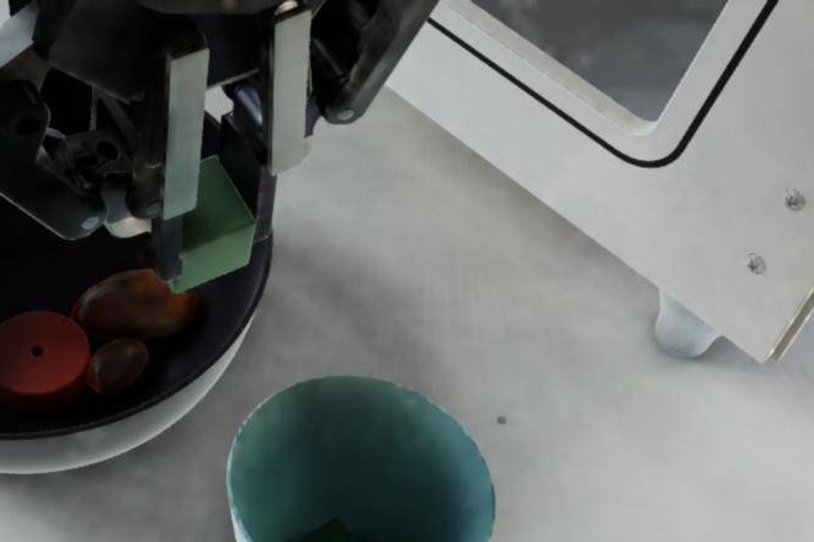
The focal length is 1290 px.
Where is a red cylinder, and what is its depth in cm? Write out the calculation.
Location: (36, 352)
Opposite edges: (37, 311), (37, 412)
Apparent size = 412 - 311 = 101 px
Actual size ≈ 3.9 cm
Distance from the camera = focal length · actual size / apparent size = 1290 · 3.9 / 101 = 49.8 cm
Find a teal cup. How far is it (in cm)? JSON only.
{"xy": [308, 461], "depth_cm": 42.9}
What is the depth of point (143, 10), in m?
0.27
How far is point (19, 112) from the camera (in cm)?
27.3
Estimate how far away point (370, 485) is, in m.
0.44
